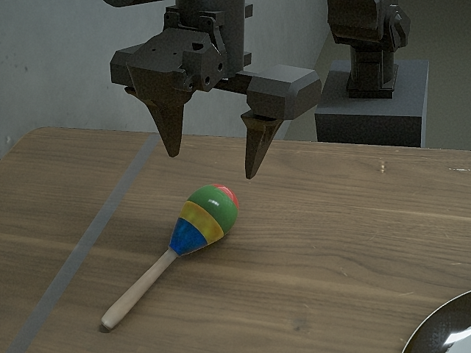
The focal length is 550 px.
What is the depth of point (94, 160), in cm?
76.7
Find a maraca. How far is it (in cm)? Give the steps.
Location: (219, 214)
Endpoints: (100, 322), (231, 191)
Size in the image = √((231 − 100)² + (322 − 191)²) = 185 px
Real size ≈ 18.6 cm
Distance = focal length × real size / size in the image = 550 × 18.6 / 185 = 55.3 cm
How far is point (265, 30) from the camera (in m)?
1.852
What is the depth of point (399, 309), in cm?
50.3
